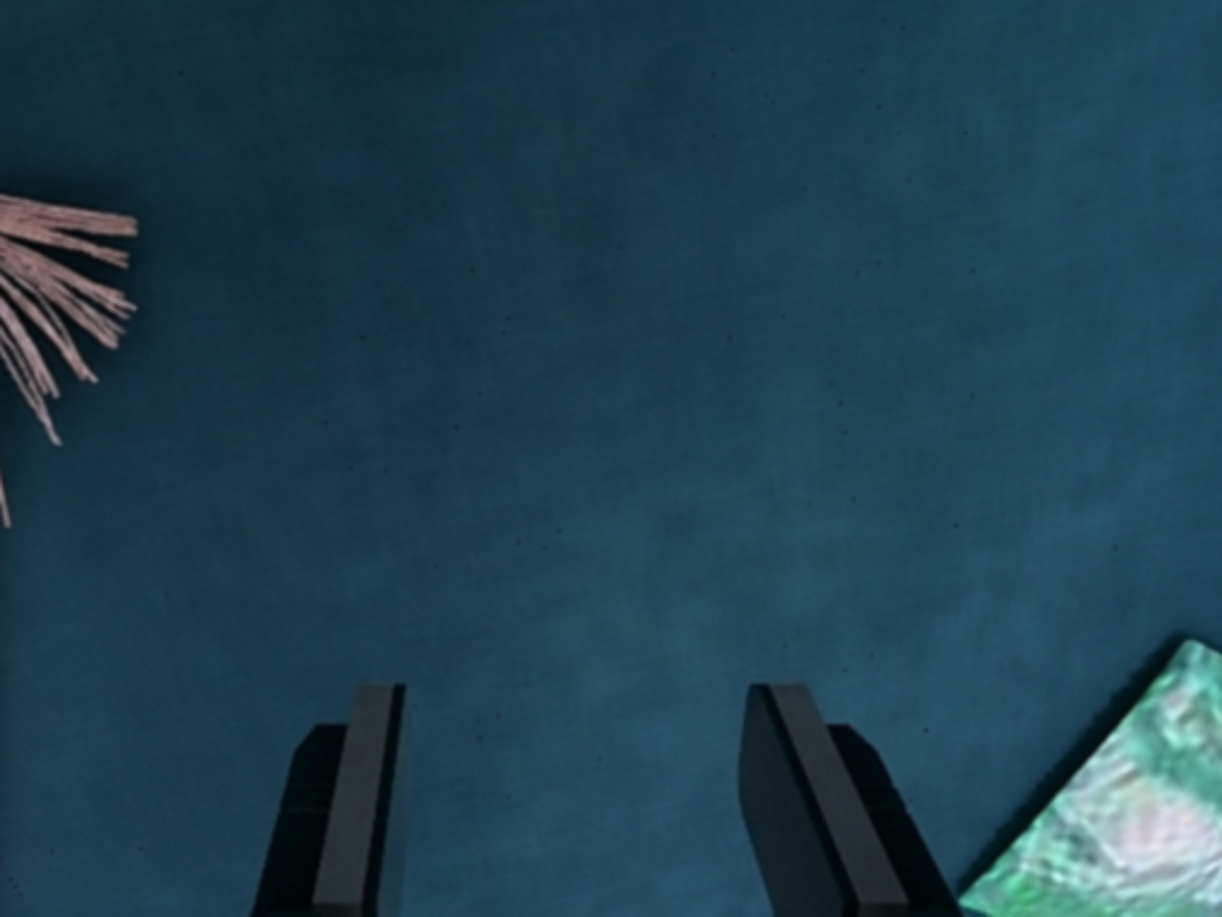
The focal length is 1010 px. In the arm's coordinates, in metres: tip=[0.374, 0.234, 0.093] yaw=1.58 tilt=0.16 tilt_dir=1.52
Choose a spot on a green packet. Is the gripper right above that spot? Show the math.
Green packet: pixel (1196, 759)
Spot straight below the gripper: (483, 476)
Gap right in the image ≈ 0.190 m
Gap up in the image ≈ -0.096 m
Image right, in the arm's axes = (cos(yaw), sin(yaw)) = (cos(1.58), sin(1.58)) = (-0.009, 1.000)
Image up, in the arm's axes = (-sin(yaw), cos(yaw)) = (-1.000, -0.009)
Move = gap right × image right + gap up × image up = 0.190 × (-0.009, 1.000) + (-0.096) × (-1.000, -0.009) = (0.094, 0.191) m
Goal = tip + move = (0.374, 0.234) + (0.094, 0.191) = (0.468, 0.425) m
Length of the move = √(0.094² + 0.191²) = 0.213 m
Lined up (within 0.02 m)? 0.213 ≥ 0.02, so no
